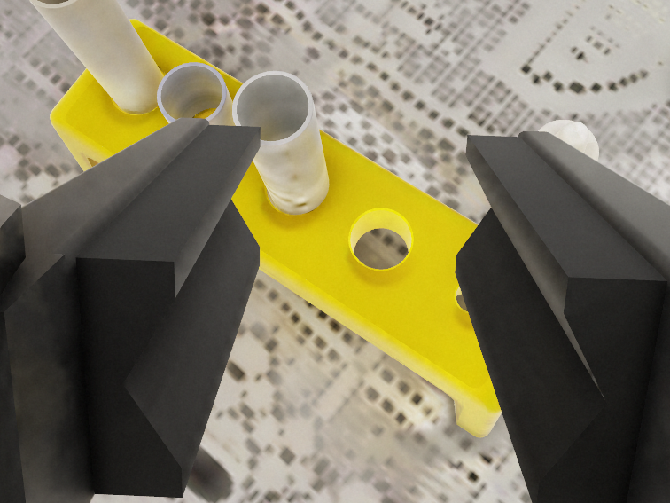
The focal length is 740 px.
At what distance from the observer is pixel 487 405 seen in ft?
0.604

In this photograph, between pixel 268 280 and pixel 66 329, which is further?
pixel 268 280

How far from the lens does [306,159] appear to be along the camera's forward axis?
0.534 ft

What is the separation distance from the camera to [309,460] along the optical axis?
230mm

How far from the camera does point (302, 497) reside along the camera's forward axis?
0.746 ft

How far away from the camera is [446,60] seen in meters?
0.259

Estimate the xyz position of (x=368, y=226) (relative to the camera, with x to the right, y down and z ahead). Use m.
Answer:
(0.009, -0.007, 0.207)

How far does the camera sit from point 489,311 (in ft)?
0.296

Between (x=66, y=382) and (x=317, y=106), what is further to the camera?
(x=317, y=106)

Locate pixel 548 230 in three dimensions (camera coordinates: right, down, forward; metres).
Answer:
(0.019, -0.002, 0.066)

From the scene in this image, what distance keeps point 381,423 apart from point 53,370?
0.612 feet

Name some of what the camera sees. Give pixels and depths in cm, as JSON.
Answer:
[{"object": "test tube", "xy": [73, 17], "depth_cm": 16.0}]

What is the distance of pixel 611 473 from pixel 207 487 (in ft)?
0.612

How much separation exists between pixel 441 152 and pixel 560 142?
154 millimetres

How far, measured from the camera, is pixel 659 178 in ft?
0.801

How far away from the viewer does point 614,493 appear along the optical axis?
0.206ft

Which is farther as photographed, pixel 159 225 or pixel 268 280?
pixel 268 280

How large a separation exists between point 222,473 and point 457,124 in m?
0.138
